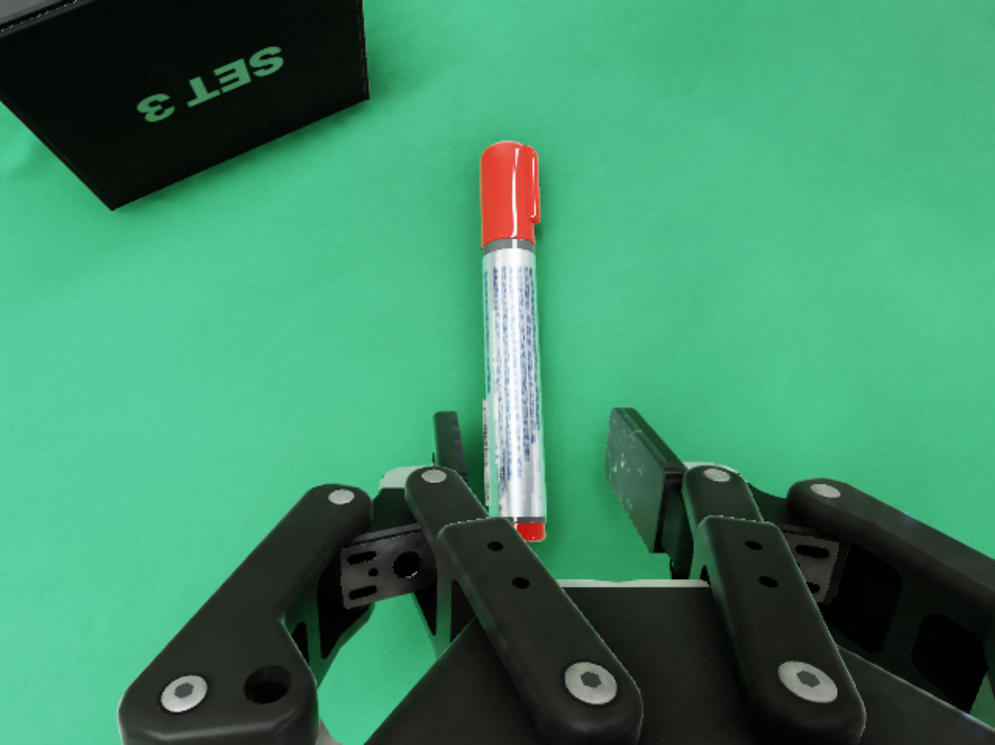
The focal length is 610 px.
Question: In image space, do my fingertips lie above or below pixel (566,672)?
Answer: above

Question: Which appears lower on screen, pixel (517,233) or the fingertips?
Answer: the fingertips

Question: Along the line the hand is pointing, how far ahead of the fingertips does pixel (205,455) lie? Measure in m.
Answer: 0.019

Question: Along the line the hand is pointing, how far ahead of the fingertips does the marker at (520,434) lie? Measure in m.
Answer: 0.009

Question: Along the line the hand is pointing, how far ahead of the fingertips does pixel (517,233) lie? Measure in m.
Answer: 0.041

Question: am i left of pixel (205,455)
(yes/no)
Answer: no

